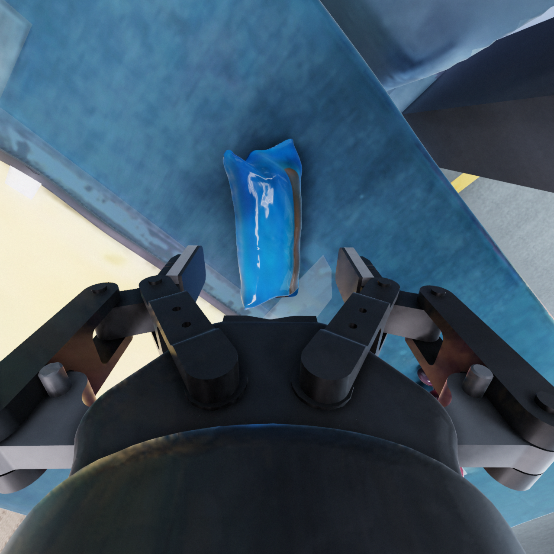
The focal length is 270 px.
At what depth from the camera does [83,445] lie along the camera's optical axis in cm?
5.3

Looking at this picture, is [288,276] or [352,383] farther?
[288,276]

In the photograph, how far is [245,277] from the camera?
0.644 feet

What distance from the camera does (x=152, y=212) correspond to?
206 mm

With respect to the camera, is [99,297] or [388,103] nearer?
[99,297]

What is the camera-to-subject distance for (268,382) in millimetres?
66

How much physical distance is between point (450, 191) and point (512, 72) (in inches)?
11.08

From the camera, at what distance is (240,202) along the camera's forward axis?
0.552 ft

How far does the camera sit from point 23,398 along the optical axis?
0.206 ft

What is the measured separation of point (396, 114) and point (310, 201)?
77 mm

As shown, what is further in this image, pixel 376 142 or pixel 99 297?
pixel 376 142

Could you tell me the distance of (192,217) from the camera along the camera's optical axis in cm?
20.9

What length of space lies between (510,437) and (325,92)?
19.0 cm

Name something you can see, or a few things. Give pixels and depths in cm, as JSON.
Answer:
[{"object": "blue snack bar", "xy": [278, 235], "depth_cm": 17.6}]

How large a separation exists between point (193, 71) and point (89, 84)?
6.5cm

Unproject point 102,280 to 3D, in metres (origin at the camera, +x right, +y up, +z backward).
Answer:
(-0.146, -0.003, -0.228)

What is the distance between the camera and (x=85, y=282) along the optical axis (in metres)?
0.229

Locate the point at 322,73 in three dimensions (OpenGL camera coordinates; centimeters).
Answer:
(2.8, 12.5, -16.8)
